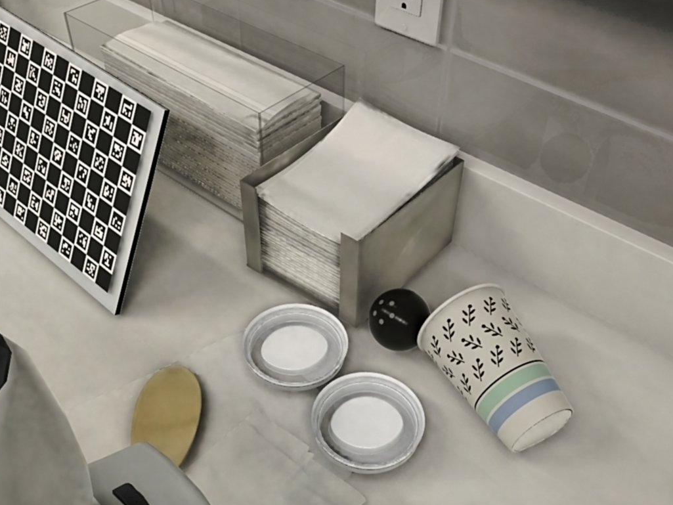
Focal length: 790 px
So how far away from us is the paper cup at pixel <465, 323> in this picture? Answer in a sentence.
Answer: The paper cup at pixel <465, 323> appears at a camera distance of 65.0 centimeters.
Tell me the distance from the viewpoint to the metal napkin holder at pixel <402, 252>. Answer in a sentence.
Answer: The metal napkin holder at pixel <402, 252> lies at roughly 74.2 centimeters from the camera.
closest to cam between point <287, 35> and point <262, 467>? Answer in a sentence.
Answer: Comparing how far point <287, 35> and point <262, 467> are from the camera, the nearer is point <262, 467>.
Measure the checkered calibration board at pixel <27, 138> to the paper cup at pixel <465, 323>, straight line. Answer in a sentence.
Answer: distance from the checkered calibration board at pixel <27, 138> to the paper cup at pixel <465, 323> is roughly 46.6 centimeters
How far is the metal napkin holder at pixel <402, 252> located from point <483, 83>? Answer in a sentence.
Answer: In the real scene, the metal napkin holder at pixel <402, 252> and point <483, 83> are separated by 17.2 centimeters, point to point.
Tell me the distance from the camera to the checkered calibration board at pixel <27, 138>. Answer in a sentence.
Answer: Along the camera's viewing axis, the checkered calibration board at pixel <27, 138> is 78.9 centimeters out.
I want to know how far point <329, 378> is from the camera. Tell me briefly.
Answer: In camera coordinates, point <329, 378> has a depth of 68.8 centimeters.
